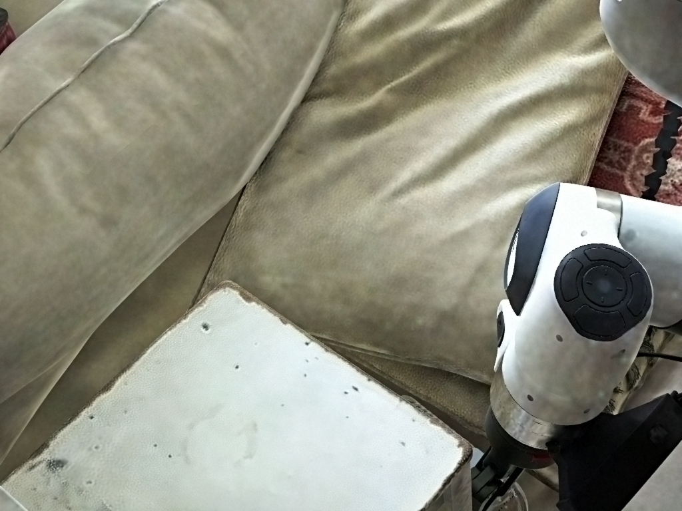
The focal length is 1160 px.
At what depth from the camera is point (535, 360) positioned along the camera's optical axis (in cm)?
83.5

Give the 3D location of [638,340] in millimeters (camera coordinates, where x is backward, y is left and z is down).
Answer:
(-805, -207, 59)

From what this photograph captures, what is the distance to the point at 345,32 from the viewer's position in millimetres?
1191

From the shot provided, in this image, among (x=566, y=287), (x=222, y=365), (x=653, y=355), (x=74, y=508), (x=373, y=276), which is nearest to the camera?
(x=566, y=287)

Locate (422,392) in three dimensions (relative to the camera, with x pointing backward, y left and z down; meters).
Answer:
(-1.168, -0.082, 0.138)

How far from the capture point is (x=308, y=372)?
92.2 cm

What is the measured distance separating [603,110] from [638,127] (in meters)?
0.055

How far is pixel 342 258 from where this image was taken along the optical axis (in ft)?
3.713

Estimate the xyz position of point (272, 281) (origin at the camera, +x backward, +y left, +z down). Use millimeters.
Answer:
(-1155, 69, 26)

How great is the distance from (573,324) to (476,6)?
50.7 cm

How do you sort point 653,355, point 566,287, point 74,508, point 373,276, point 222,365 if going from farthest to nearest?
point 373,276 > point 653,355 > point 222,365 > point 74,508 > point 566,287

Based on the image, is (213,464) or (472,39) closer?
(213,464)

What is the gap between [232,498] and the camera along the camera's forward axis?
860mm

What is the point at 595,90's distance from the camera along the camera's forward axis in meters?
1.207

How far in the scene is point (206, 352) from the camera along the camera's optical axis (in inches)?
37.11

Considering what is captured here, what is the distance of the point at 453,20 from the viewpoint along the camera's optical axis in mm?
1191

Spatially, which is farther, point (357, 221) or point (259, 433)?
point (357, 221)

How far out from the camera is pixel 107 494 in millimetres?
872

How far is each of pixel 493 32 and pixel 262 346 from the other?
0.456m

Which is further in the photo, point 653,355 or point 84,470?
point 653,355

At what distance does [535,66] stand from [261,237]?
334 millimetres

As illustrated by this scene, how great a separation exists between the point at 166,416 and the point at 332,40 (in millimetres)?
473

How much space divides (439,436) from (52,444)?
300 mm
